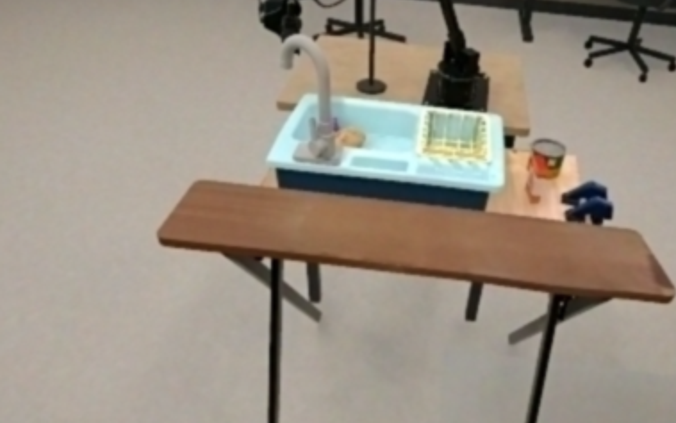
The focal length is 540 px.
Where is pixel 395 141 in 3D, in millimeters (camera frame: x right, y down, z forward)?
(113, -135, 1060)

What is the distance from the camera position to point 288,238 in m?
0.710

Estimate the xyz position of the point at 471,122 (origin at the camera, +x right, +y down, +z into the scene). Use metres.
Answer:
(0.256, -0.171, 1.020)

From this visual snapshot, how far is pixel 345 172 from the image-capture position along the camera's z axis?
87.2 centimetres

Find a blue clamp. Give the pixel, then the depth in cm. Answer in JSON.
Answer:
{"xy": [585, 207], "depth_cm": 87.0}

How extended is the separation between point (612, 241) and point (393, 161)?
36.8 cm

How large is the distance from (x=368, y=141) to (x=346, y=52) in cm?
60.1

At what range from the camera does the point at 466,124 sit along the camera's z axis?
1.024 m

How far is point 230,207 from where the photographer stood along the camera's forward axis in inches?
30.14

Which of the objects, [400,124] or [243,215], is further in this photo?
[400,124]

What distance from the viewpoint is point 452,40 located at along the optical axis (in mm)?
1204

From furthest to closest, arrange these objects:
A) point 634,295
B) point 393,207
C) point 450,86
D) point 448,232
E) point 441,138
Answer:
point 450,86
point 441,138
point 393,207
point 448,232
point 634,295

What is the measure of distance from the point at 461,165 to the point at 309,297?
103.8cm

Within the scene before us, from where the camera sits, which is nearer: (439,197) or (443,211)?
(443,211)

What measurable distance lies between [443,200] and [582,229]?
234 mm

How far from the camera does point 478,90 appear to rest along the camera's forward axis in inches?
53.46

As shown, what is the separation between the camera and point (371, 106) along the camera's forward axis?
105.4 cm

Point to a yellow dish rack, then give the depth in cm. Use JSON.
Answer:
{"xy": [428, 154], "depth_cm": 89.4}

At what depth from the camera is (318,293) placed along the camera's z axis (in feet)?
5.766

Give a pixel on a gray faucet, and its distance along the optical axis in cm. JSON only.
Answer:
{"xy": [325, 122], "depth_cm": 84.6}
